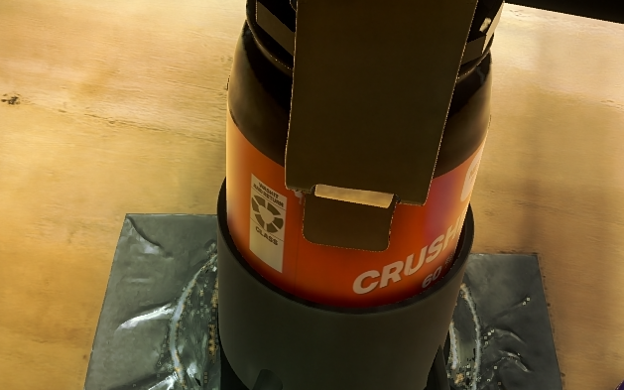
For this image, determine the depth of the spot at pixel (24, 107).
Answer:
15.1 inches
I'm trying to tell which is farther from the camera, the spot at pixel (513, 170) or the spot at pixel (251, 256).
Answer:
the spot at pixel (513, 170)
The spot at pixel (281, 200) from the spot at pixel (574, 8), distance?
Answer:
24.5 inches
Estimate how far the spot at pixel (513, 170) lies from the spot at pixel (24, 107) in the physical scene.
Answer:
8.6 inches
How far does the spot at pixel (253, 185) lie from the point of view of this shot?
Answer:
8.9 inches
